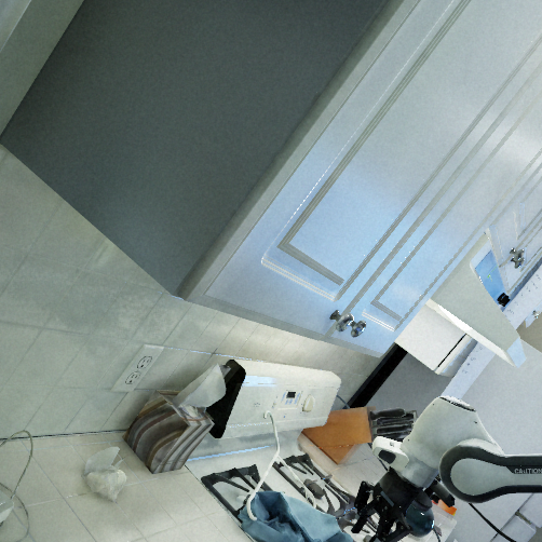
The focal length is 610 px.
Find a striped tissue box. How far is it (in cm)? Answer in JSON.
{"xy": [162, 439], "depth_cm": 121.5}
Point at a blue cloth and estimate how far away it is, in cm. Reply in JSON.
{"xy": [283, 534], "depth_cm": 122.7}
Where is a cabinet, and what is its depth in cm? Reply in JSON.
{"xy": [300, 256], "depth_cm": 61.7}
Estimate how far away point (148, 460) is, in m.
1.22
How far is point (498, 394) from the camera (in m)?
2.42
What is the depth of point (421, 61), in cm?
53.7
